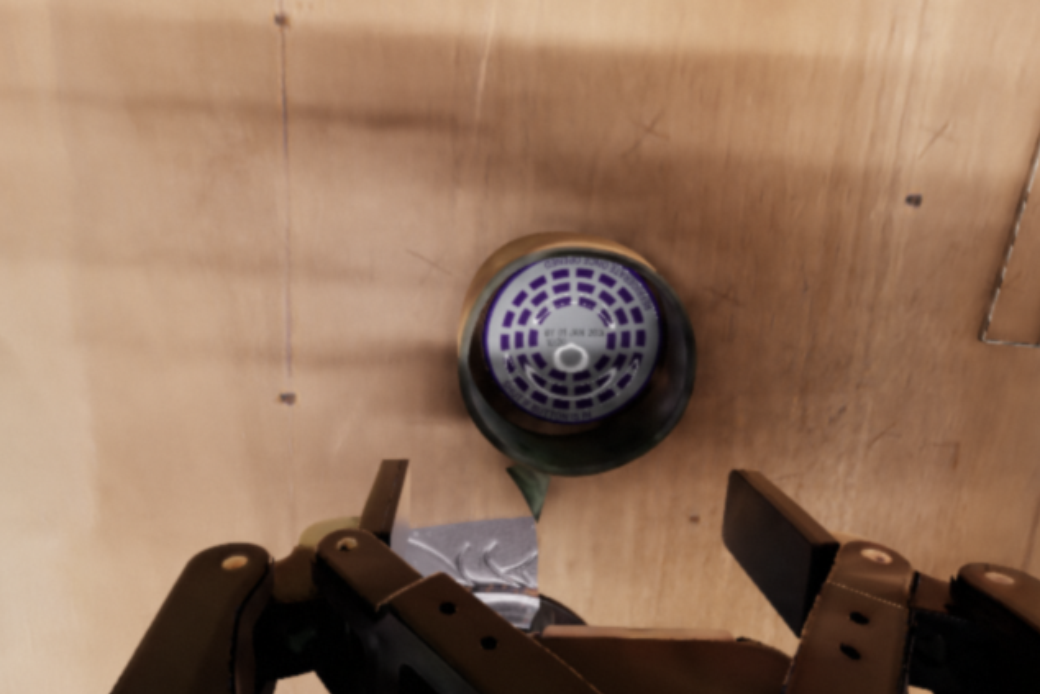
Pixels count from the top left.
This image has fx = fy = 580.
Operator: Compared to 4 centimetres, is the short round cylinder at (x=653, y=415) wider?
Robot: Yes.
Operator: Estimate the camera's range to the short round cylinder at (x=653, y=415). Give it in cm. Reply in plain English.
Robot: The depth is 21.2 centimetres.
